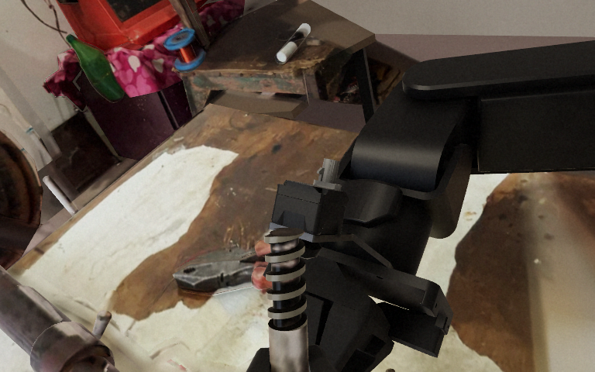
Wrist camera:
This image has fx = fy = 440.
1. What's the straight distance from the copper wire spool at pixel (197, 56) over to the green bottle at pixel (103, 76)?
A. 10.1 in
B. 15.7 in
B. 15.7 in
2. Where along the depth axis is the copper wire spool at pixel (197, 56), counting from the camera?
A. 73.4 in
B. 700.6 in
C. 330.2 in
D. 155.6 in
A. 73.4 in
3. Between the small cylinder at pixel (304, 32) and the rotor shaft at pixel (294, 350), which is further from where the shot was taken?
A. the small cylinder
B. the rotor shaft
A. the small cylinder
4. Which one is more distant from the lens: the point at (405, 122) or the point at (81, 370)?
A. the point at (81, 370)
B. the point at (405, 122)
A. the point at (81, 370)
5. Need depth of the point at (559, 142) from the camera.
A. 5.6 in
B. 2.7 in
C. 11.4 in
C. 11.4 in
